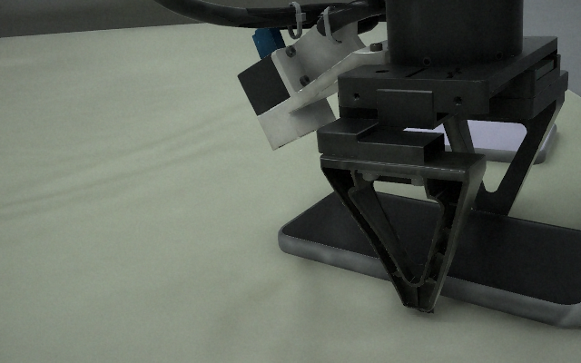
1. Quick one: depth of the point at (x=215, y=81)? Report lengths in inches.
roughly 28.9 in
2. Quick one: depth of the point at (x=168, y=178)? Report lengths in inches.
roughly 18.2 in
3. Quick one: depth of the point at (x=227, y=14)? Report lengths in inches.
roughly 12.4 in
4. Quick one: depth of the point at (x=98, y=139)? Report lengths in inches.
roughly 22.1 in
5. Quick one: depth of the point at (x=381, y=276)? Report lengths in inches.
roughly 12.4 in
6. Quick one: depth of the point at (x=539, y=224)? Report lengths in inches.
roughly 13.3 in
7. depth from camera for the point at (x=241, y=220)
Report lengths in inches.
roughly 15.3 in
